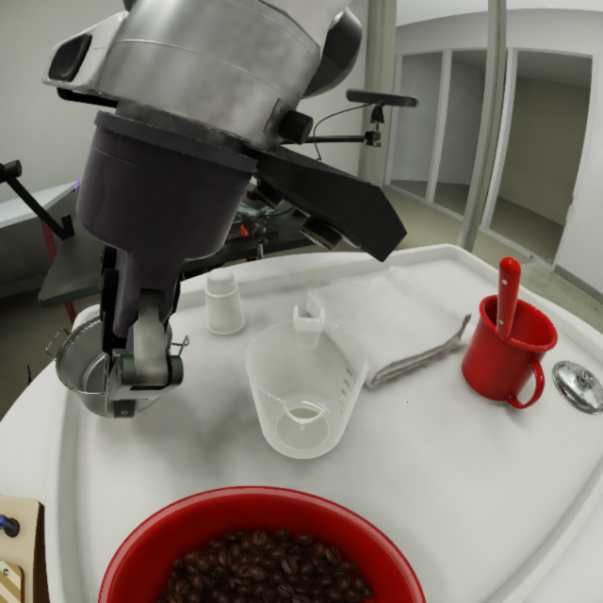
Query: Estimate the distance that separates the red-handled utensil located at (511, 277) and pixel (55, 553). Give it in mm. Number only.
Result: 358
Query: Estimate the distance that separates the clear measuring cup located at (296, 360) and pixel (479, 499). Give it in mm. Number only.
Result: 194
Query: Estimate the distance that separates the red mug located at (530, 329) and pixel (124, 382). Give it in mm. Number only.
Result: 362
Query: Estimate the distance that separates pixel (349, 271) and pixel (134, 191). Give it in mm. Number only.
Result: 399
